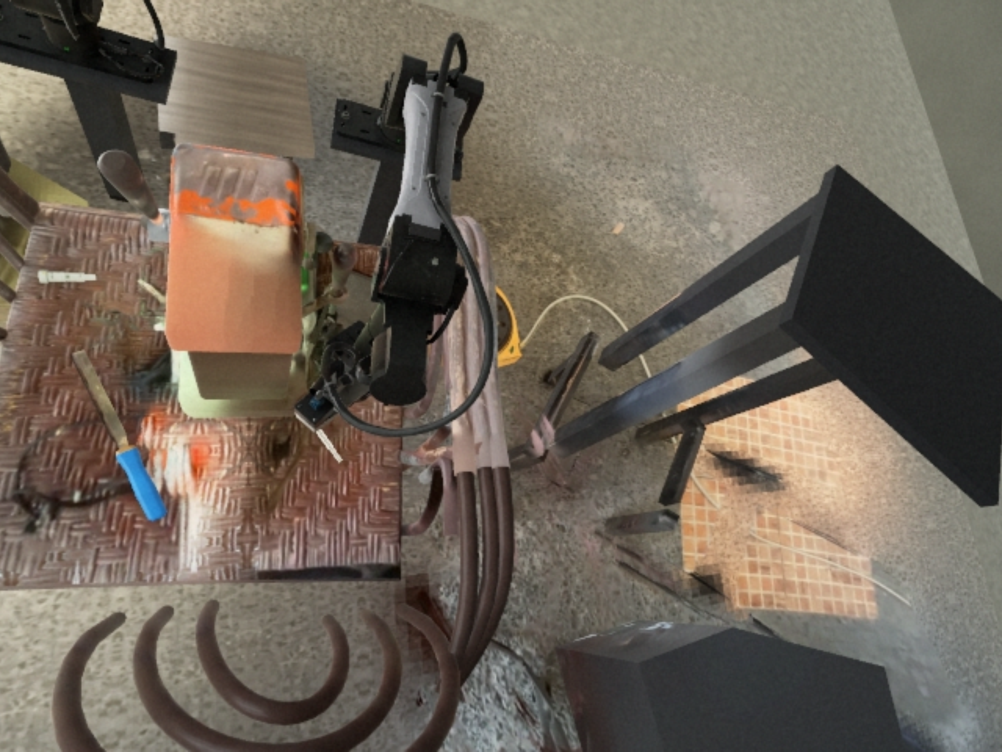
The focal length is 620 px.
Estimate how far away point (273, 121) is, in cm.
120.4
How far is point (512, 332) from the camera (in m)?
1.43
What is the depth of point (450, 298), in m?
0.65
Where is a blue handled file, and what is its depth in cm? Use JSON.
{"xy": [157, 508], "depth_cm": 77.3}
